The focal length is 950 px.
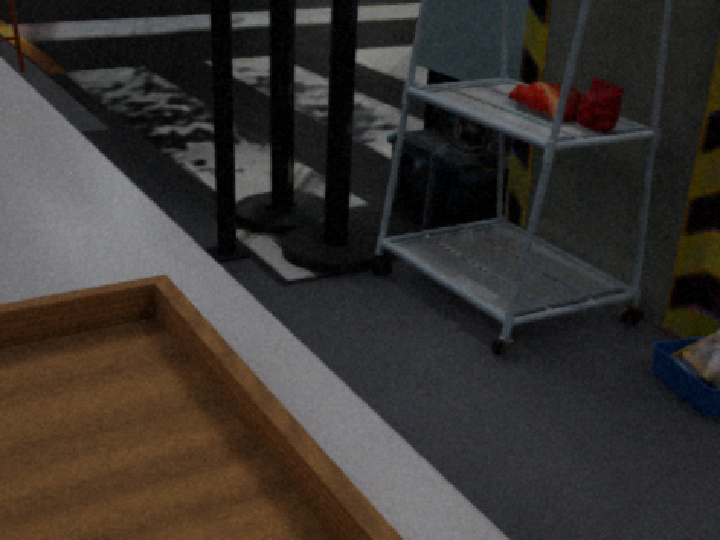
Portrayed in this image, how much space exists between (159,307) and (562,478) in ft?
4.598

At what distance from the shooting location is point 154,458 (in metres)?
0.332

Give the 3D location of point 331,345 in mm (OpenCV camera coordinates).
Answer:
(-64, 171, 2139)

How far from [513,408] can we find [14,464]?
5.467ft

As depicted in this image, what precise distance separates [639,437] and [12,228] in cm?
153.1

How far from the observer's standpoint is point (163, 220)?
56.8 centimetres

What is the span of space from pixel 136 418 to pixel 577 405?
1688mm

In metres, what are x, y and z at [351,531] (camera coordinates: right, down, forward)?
(-0.002, 0.079, 0.283)

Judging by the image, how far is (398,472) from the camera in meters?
0.344

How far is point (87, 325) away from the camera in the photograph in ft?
1.371

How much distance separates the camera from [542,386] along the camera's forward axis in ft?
6.585

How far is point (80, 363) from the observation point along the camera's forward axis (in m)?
0.392

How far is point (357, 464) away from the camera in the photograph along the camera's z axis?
34.7cm

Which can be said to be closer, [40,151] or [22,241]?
[22,241]

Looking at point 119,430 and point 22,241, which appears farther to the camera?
point 22,241

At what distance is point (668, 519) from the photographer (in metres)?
1.607

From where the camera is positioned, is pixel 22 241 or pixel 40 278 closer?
pixel 40 278

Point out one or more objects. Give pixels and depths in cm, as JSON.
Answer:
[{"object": "blue bin", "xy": [691, 392], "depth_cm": 193.9}, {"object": "rack", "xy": [516, 287], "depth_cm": 206.2}]
